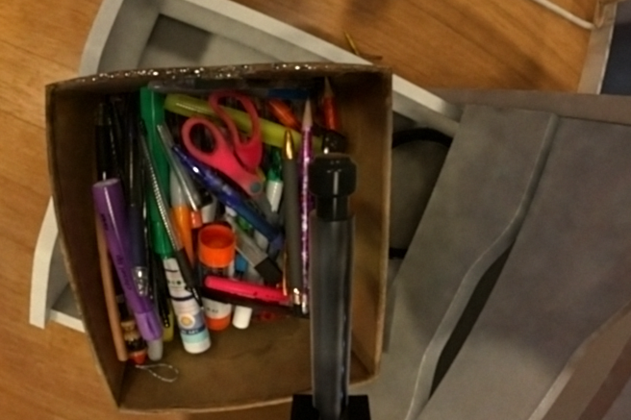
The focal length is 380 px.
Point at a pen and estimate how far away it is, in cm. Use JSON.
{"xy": [328, 252], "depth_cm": 6.5}
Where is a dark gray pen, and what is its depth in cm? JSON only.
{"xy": [290, 199], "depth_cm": 26.0}
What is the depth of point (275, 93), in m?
0.270
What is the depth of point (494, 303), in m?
0.220
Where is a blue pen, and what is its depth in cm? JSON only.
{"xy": [220, 187], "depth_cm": 24.2}
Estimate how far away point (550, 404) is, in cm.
15.8
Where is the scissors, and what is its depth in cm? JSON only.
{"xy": [252, 158], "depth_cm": 25.6}
